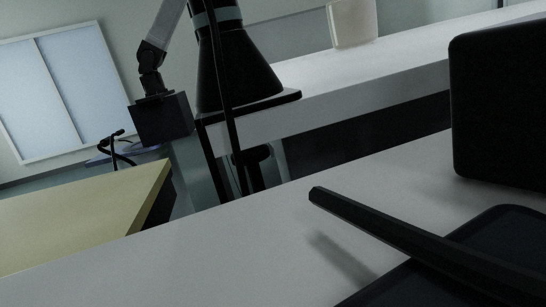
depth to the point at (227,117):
14.5 centimeters
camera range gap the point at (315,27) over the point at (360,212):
212.2 centimeters
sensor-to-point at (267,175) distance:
211.1 centimeters
